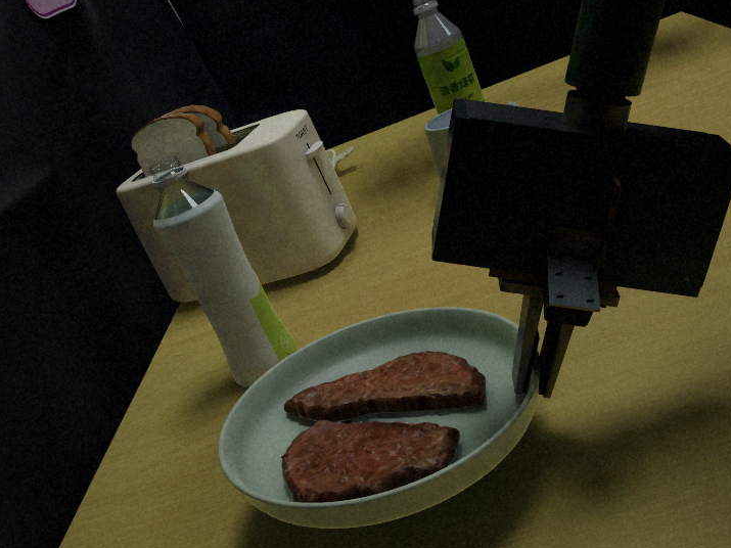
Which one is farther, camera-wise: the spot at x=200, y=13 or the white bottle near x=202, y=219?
the spot at x=200, y=13
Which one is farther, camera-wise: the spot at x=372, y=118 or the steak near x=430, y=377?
the spot at x=372, y=118
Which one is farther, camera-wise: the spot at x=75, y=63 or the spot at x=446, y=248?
the spot at x=75, y=63
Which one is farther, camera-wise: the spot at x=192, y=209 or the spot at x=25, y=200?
the spot at x=25, y=200
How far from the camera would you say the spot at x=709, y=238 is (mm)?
approx. 444 mm
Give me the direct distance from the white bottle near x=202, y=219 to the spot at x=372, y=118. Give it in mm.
approx. 1256 mm
